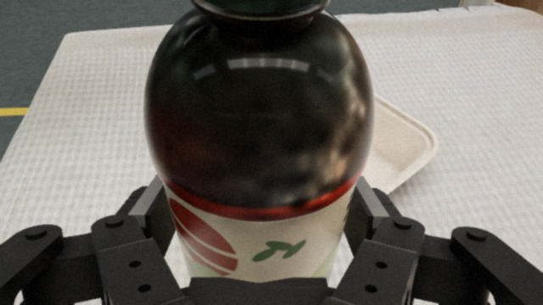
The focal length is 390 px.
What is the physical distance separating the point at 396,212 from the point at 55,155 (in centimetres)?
36.8

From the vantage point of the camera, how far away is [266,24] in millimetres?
77

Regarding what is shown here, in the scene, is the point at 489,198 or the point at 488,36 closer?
the point at 489,198

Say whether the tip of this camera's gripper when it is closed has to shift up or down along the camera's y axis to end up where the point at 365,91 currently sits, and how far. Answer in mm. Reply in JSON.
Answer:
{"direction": "up", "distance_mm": 33}

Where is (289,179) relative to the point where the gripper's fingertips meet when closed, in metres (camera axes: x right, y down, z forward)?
(0.008, -0.012, -0.067)

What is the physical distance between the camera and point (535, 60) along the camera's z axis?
1.711 ft

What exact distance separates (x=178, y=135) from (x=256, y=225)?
3.1 centimetres

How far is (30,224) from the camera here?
1.104 feet

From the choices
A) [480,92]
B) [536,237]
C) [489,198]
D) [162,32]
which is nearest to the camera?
[536,237]

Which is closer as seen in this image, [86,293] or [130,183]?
[86,293]

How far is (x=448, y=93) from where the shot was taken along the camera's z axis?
1.543 ft

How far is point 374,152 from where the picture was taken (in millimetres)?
398

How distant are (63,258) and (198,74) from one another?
0.061m

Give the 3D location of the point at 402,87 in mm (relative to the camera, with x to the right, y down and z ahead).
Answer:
(160, -79, 477)

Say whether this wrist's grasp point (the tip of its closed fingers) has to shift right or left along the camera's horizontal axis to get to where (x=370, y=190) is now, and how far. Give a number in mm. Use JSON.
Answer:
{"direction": "right", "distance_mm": 39}

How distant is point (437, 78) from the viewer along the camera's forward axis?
1.610 feet

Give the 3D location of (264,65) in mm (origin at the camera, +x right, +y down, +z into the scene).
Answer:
(-2, -18, 82)

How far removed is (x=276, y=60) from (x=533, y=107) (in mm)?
483

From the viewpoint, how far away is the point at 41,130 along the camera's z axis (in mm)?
416

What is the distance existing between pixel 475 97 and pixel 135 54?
431 millimetres

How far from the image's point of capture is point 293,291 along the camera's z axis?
0.084m

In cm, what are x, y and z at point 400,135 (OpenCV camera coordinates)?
(12.4, -1.7, 37.6)

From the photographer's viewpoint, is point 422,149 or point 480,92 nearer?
point 422,149

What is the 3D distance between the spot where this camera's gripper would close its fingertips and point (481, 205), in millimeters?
285

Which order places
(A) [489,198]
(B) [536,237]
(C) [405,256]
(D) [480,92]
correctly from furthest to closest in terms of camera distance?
(D) [480,92] > (A) [489,198] > (B) [536,237] > (C) [405,256]

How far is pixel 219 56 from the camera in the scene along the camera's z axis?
0.083m
